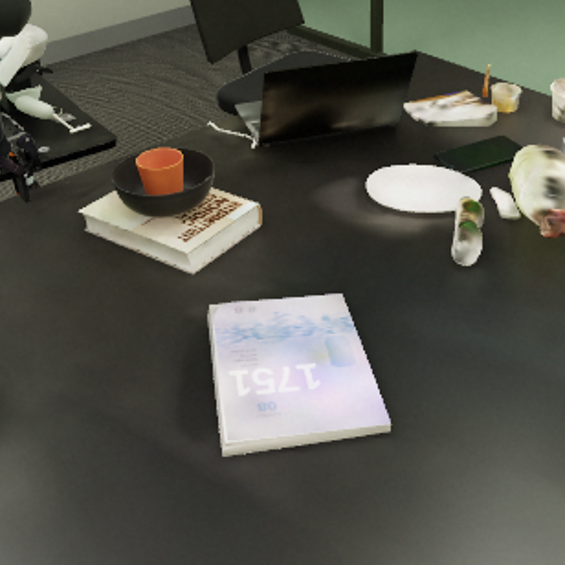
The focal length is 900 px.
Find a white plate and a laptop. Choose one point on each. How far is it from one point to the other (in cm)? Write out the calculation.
White plate: at (406, 188), depth ≈ 167.2 cm
Laptop: at (301, 116), depth ≈ 177.1 cm
Gap in the image plane ≈ 25.1 cm
Depth gap = 177.1 - 167.2 = 9.9 cm
Total distance = √(gap in the image plane² + depth gap²) = √(25.1² + 9.9²) = 27.0 cm
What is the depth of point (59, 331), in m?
1.312
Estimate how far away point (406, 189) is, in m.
1.666
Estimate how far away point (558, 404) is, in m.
1.183
